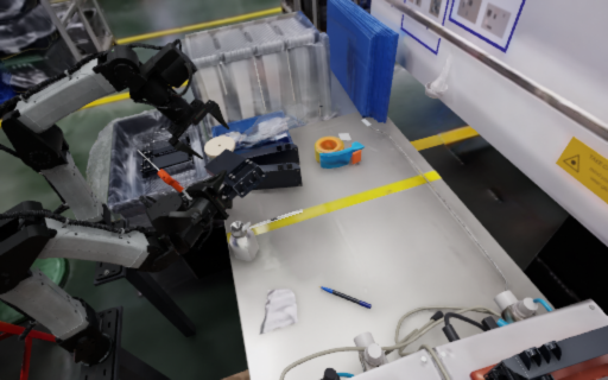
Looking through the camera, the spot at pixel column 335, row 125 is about 1.28 metres away.
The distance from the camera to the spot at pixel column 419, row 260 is 0.86 metres.
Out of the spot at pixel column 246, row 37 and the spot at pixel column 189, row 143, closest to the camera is the spot at pixel column 246, row 37.
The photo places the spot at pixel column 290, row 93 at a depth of 1.22 metres.
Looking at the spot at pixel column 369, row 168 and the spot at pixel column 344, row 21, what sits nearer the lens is the spot at pixel column 369, row 168.
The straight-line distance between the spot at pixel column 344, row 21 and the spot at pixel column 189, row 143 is 0.84 metres.
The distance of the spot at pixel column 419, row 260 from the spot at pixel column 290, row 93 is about 0.74 metres.
